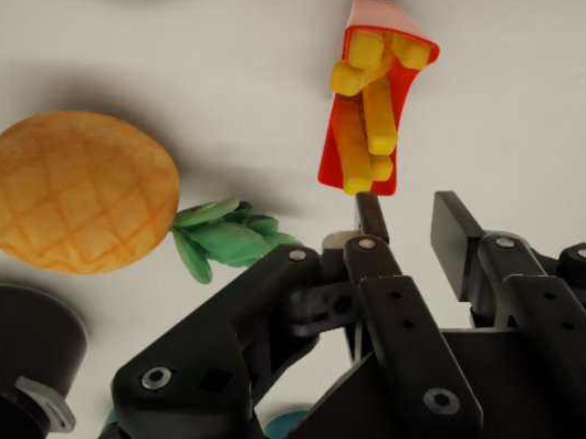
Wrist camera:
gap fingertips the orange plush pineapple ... 14.1cm.
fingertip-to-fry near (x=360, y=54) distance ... 6.1cm.
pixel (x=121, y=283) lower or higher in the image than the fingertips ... Lower.
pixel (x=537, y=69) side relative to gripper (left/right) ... Right.
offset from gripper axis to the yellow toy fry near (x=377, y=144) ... 0.4cm left / 1.5cm up.
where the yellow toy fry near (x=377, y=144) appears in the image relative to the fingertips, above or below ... Above.
